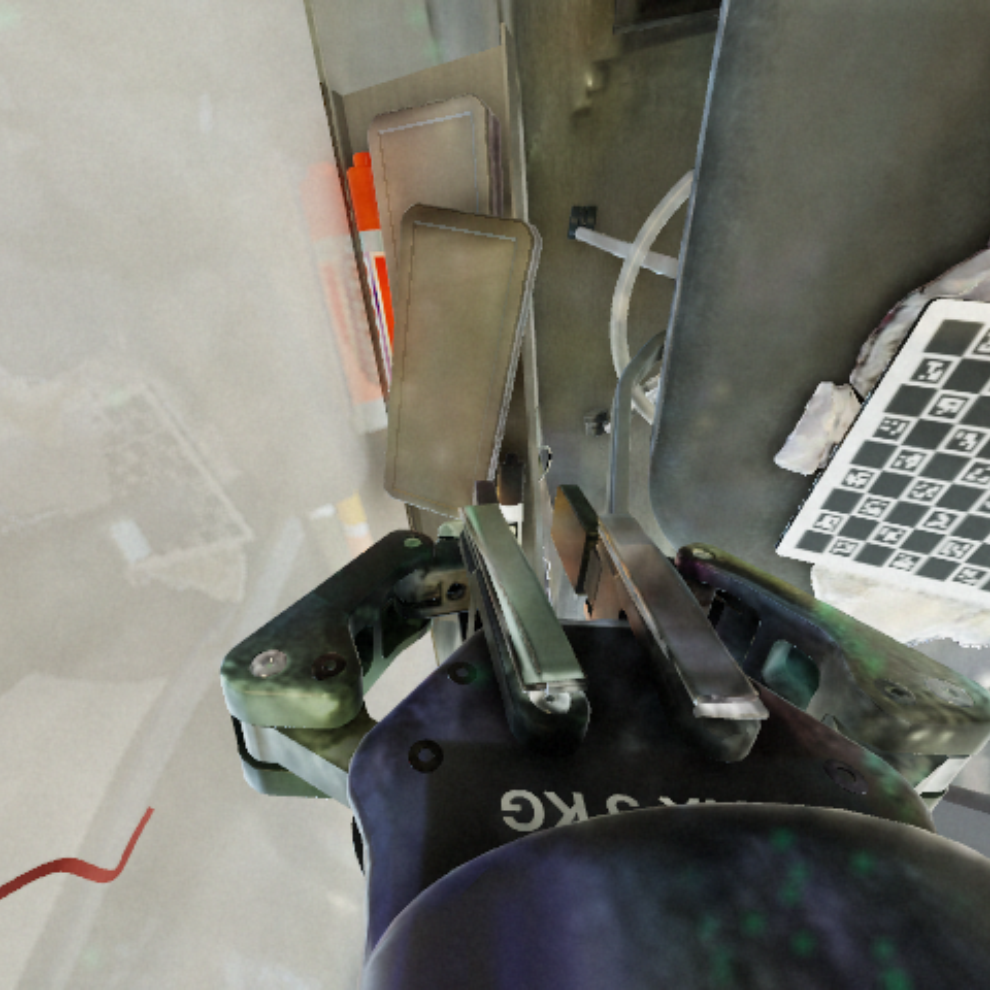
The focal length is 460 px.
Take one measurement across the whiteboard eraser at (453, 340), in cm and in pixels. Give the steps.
Real size ≈ 12.5 cm
Edge pixels: (425, 509), (475, 212)
Size in the image = √((475 − 425)² + (509 − 212)²) = 301 px
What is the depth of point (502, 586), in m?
0.088
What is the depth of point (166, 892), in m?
0.118
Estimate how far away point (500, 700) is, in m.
0.076
